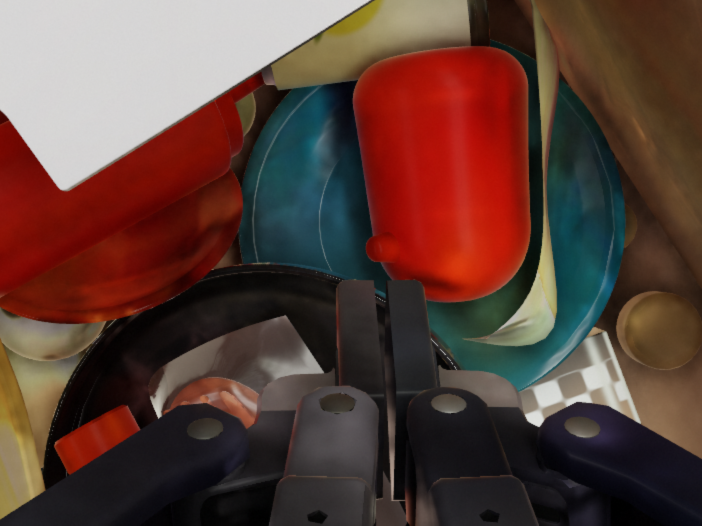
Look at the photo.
gap fingertips the pale yellow curved sheet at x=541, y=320 (cm) ... 8
lateral move to align with the brown short cylinder at x=675, y=332 (cm; use signs: + is right) ... +8
the spot at pixel x=282, y=290 side-to-side offset from the jaws (cm; count right as positive) ... -2
gripper advance to level with the brown short cylinder at x=675, y=332 (cm) ... 7
